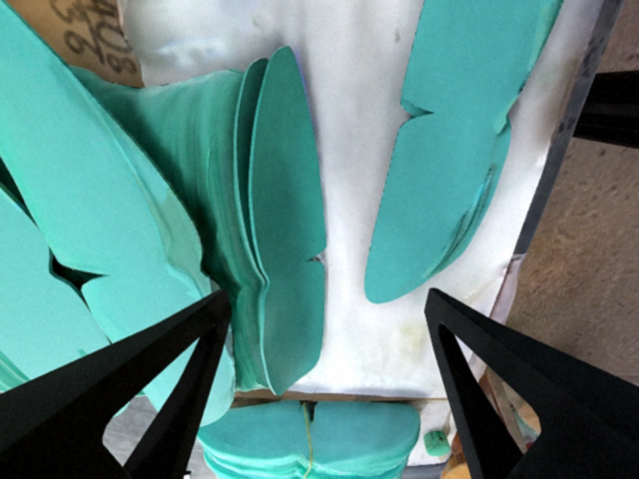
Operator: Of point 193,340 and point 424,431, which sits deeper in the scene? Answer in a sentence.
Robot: Given point 193,340 and point 424,431, the farther one from the lens is point 424,431.
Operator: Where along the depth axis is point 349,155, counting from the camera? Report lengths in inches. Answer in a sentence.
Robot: Measured from the camera, point 349,155 is 6.5 inches away.
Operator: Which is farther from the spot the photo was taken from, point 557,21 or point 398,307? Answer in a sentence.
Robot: From the camera's viewpoint, the farther of point 557,21 and point 398,307 is point 398,307.
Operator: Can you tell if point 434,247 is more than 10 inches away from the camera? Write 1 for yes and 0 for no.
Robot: 0
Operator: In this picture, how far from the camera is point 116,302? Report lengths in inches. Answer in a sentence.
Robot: Looking through the camera, point 116,302 is about 6.4 inches away.
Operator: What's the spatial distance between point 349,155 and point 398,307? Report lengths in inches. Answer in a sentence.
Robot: The segment joining point 349,155 and point 398,307 has a length of 5.4 inches.
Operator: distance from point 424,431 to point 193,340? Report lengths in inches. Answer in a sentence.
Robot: A straight line from point 424,431 to point 193,340 would be 15.5 inches long.
